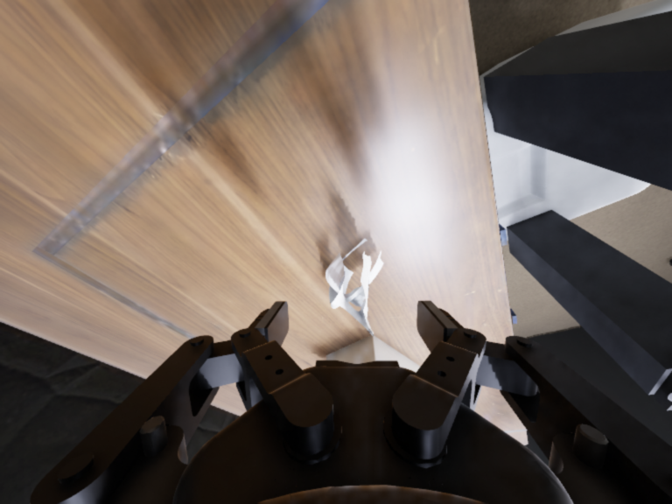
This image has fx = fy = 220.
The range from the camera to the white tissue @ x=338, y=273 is 21.1 centimetres.
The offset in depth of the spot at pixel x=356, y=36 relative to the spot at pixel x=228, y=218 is -8.7 centimetres.
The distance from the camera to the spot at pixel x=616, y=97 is 29.3 centimetres.
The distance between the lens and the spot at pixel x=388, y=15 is 13.3 centimetres.
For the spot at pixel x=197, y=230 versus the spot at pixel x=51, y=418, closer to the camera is the spot at pixel x=197, y=230.
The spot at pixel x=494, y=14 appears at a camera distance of 72.2 centimetres.
